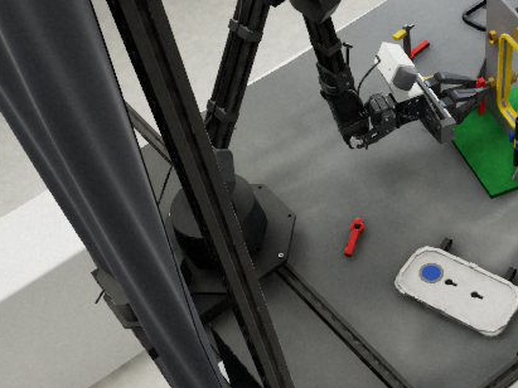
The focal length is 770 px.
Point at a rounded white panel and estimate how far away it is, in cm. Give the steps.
Pixel: (500, 308)
Opposite edges: (410, 256), (516, 311)
Apparent size = sqrt((516 - 410)^2 + (311 - 256)^2) = 119 px
Real size: about 16.5 cm
Distance from the camera = focal length * real size / apparent size = 770 * 16.5 / 119 = 106.8 cm
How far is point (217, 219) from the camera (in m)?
0.477
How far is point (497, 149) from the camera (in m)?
1.211
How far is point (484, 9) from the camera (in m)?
1.447
